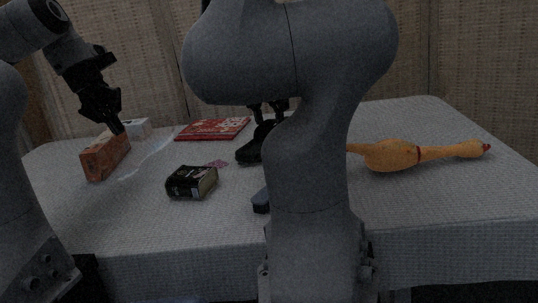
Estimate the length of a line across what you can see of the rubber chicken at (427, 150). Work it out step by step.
True size ≈ 27.5 cm
Endpoints: (363, 158), (488, 143)
Apparent size = √((488 − 363)² + (158 − 143)²) = 126 px
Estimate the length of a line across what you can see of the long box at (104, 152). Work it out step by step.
True size ≈ 9.7 cm
Endpoints: (93, 141), (117, 165)
Apparent size = √((117 − 93)² + (165 − 141)²) = 34 px
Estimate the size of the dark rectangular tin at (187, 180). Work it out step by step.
True size ≈ 12.6 cm
Endpoints: (165, 180), (217, 182)
Apparent size = √((217 − 165)² + (182 − 180)²) = 52 px
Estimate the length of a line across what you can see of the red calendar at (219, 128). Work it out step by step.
True size ≈ 22.0 cm
Endpoints: (180, 131), (243, 127)
Apparent size = √((243 − 180)² + (131 − 127)²) = 63 px
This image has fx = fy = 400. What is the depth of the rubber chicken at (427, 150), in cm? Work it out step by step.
Depth = focal length × true size / apparent size = 400 × 27.5 / 126 = 87.3 cm
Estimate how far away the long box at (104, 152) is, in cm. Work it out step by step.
Depth = focal length × true size / apparent size = 400 × 9.7 / 34 = 114.1 cm
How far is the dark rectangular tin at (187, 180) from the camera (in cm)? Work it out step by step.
Depth = focal length × true size / apparent size = 400 × 12.6 / 52 = 96.9 cm
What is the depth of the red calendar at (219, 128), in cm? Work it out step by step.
Depth = focal length × true size / apparent size = 400 × 22.0 / 63 = 139.7 cm
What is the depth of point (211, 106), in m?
1.63
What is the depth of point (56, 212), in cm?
97.9
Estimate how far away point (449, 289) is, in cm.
150.9
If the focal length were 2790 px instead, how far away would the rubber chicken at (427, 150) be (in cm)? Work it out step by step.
Depth = focal length × true size / apparent size = 2790 × 27.5 / 126 = 608.9 cm
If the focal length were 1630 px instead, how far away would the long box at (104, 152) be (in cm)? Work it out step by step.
Depth = focal length × true size / apparent size = 1630 × 9.7 / 34 = 465.0 cm
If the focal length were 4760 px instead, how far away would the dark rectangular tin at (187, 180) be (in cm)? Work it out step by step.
Depth = focal length × true size / apparent size = 4760 × 12.6 / 52 = 1153.4 cm
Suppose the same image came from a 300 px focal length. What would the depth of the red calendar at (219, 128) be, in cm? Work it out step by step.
Depth = focal length × true size / apparent size = 300 × 22.0 / 63 = 104.8 cm
